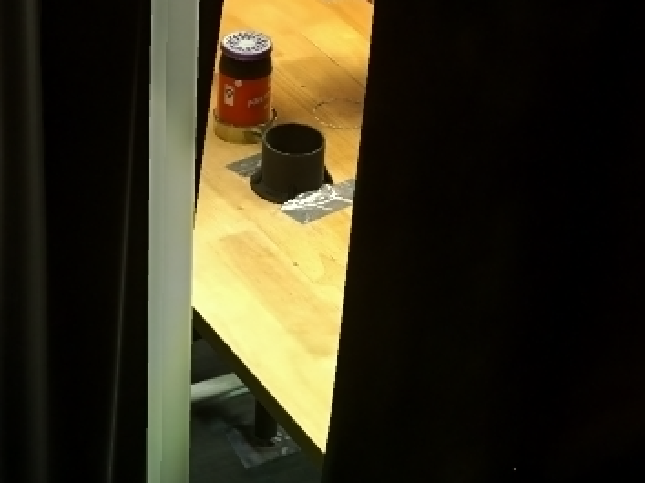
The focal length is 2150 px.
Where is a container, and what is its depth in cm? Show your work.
Position in the image: (243, 95)
Opposite edges: (216, 89), (273, 89)
Span in pixels = 273 - 216 = 57 px
Physical span ≈ 7.3 cm
Depth = focal length × physical span / span in pixels = 2150 × 7.3 / 57 = 275.4 cm
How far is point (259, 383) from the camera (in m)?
2.350
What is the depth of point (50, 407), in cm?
213.8
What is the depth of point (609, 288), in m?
2.106
